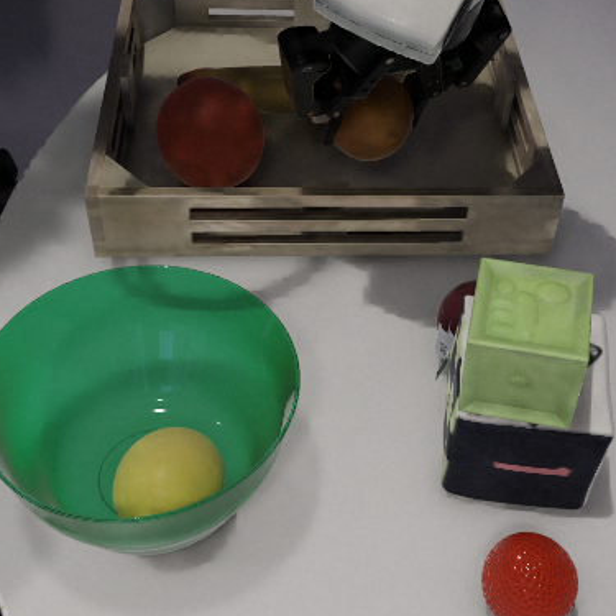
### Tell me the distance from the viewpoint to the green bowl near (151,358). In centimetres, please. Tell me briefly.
55.2 cm or so.

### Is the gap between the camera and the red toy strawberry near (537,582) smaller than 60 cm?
Yes.

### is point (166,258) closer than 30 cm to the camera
No.

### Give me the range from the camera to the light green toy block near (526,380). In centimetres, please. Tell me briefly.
44.9 cm or so.

